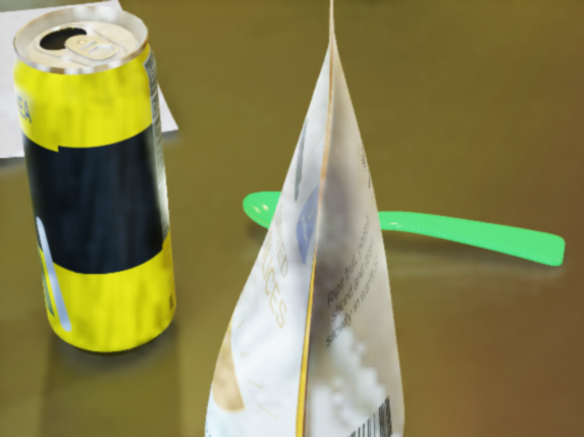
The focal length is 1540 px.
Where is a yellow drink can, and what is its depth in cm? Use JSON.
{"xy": [68, 57], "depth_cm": 60.2}
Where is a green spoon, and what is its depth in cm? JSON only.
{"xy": [497, 235], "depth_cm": 73.2}
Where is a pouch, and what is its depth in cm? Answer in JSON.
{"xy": [285, 389], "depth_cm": 51.6}
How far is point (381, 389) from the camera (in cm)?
55.5
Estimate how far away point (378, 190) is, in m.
0.777
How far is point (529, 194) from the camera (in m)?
0.774
